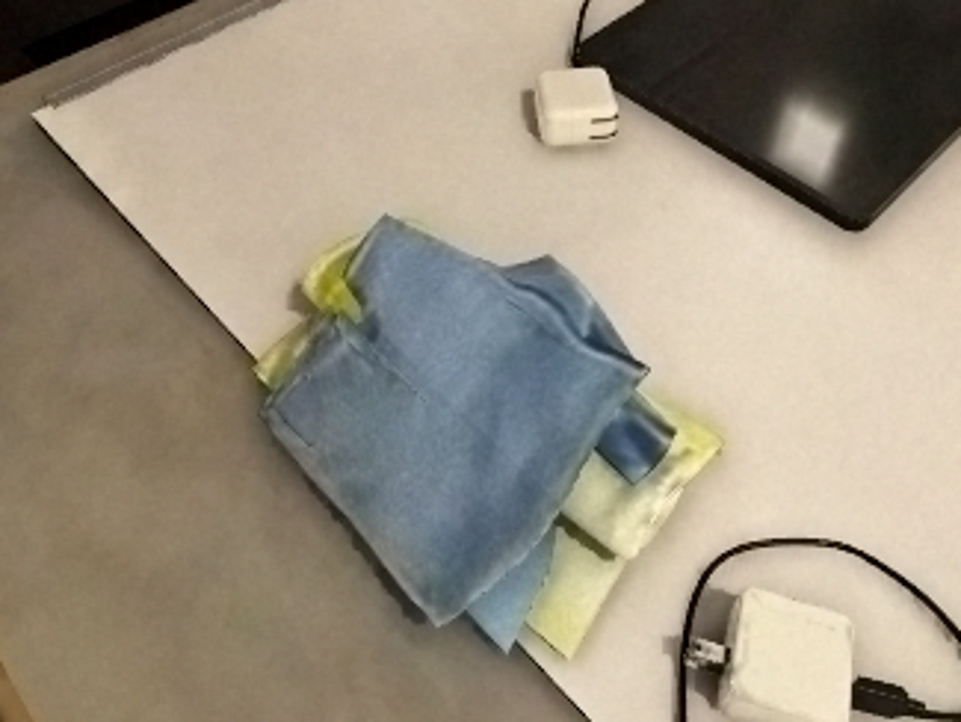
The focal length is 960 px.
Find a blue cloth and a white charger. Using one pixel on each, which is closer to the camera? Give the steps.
Blue cloth: pixel (453, 492), depth ≈ 39.9 cm
White charger: pixel (586, 96), depth ≈ 57.3 cm
Comparison: 39.9 < 57.3
Answer: blue cloth
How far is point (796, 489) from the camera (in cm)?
44.1
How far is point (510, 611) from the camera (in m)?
0.393
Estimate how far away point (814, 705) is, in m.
0.353
